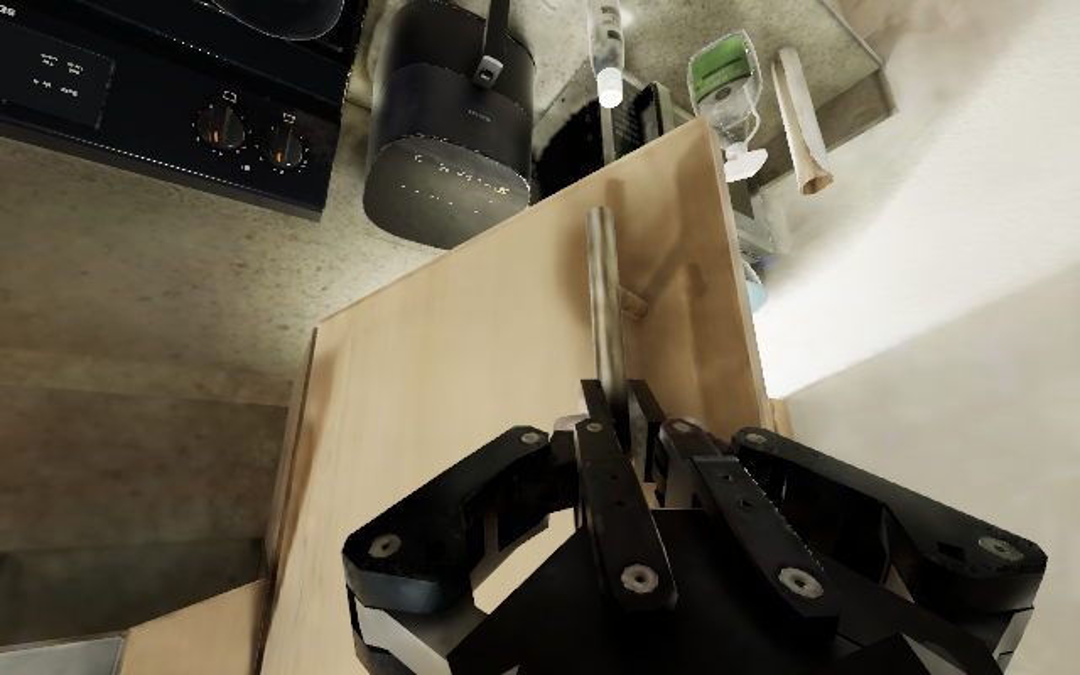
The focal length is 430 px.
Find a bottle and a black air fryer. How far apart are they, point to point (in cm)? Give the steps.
Bottle: pixel (608, 88), depth: about 62.3 cm
Black air fryer: pixel (471, 156), depth: about 63.6 cm
Offset in the image plane: about 21.8 cm
Depth offset = 63.6 - 62.3 = 1.3 cm
Total distance = sqrt(offset in the image plane^2 + depth offset^2) = sqrt(21.8^2 + 1.3^2) = 21.8 cm
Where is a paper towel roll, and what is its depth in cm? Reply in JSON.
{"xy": [792, 110], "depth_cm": 75.2}
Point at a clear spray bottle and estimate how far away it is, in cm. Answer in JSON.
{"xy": [724, 73], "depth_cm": 73.9}
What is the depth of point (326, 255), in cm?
76.5
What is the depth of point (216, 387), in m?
0.627
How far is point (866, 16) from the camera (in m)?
0.878
